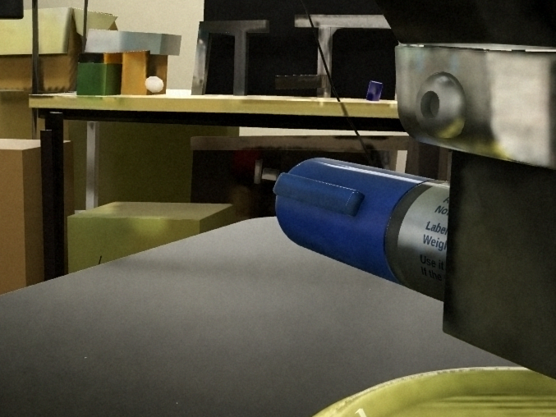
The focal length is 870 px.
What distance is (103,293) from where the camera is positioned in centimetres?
53.1

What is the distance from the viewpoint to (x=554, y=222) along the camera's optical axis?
9.8 cm

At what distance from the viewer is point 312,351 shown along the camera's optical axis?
42.9cm

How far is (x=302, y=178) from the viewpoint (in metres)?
0.15

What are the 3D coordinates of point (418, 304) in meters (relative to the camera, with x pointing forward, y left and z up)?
(0.523, -0.084, -0.057)

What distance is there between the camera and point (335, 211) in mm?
143

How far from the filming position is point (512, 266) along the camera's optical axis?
0.10 m

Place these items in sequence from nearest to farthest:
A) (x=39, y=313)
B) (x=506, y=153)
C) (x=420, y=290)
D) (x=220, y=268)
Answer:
(x=506, y=153) < (x=420, y=290) < (x=39, y=313) < (x=220, y=268)

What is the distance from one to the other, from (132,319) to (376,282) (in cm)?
17.6

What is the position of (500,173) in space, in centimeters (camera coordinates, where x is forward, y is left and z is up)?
(10.4, -2.6, 0.4)

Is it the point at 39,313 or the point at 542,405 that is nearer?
the point at 542,405

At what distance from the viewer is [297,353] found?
1.397 feet

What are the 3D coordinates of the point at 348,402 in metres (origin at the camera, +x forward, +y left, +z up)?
(0.130, -0.011, -0.029)

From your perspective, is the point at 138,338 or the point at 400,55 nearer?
the point at 400,55

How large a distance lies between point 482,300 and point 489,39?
35 mm

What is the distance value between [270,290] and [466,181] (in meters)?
0.44

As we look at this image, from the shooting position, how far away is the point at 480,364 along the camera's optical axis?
416mm

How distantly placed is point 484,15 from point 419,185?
0.163ft

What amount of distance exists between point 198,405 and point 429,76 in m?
0.28

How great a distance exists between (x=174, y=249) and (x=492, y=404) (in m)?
0.54

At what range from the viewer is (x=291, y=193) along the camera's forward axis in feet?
0.50

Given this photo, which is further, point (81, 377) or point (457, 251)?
point (81, 377)

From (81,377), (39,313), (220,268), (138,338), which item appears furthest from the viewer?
(220,268)
